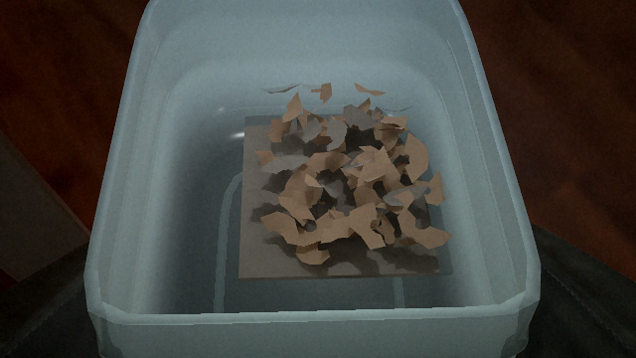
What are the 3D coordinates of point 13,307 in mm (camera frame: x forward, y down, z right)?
(70, 12, -28)

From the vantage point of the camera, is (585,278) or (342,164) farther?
(342,164)

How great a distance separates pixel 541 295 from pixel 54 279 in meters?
0.050

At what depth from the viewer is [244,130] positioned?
130 mm

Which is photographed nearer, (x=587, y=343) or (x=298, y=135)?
(x=587, y=343)

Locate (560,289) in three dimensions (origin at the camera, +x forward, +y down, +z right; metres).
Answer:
(0.073, 0.011, 0.023)

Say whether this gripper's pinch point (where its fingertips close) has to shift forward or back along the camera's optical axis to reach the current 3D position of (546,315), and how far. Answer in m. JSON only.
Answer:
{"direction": "back", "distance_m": 0.020}

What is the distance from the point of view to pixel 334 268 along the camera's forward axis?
11.0cm

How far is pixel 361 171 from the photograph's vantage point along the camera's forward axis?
0.114 meters

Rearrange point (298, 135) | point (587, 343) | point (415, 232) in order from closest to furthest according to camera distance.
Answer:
point (587, 343) → point (415, 232) → point (298, 135)

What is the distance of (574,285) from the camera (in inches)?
2.83

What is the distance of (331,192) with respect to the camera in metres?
0.117

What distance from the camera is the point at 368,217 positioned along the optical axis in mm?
109

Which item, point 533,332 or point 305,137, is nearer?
point 533,332

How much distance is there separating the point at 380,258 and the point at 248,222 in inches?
0.82

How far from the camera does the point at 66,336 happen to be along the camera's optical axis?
0.073 metres

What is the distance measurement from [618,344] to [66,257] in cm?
5.8

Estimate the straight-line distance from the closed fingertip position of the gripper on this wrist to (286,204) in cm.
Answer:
1.6

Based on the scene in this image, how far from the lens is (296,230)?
4.35 inches

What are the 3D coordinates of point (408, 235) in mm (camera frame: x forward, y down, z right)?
(106, 8, 13)

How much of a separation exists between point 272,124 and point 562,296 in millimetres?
64

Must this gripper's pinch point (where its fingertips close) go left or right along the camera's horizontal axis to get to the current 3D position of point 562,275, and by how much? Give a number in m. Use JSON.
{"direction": "right", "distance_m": 0.025}

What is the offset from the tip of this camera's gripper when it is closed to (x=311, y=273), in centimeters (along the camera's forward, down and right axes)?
(1.2, 0.2, 0.0)

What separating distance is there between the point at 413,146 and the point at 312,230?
0.067 ft

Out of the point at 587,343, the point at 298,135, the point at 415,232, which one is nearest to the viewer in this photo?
the point at 587,343

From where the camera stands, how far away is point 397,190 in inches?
4.53

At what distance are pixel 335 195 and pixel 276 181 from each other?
1.1 cm
